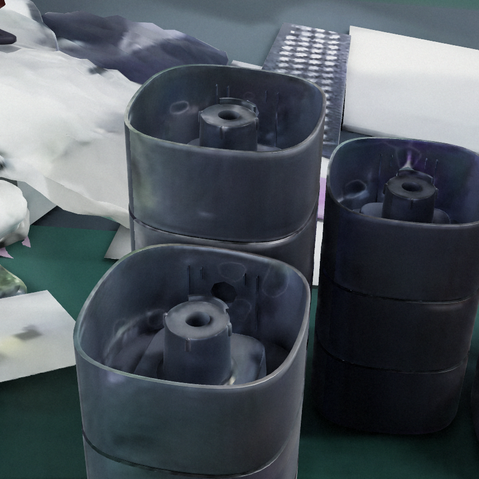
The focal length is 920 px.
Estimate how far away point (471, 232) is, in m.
0.410
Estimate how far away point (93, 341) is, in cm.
35.0
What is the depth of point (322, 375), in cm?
46.6
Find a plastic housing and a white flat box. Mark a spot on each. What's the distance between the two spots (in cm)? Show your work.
Plastic housing: at (179, 147), depth: about 35.9 cm
White flat box: at (456, 98), depth: about 83.7 cm
Offset in the image plane: about 18.3 cm
Depth offset = 83.7 - 35.9 = 47.8 cm
Total distance = sqrt(offset in the image plane^2 + depth offset^2) = sqrt(18.3^2 + 47.8^2) = 51.2 cm
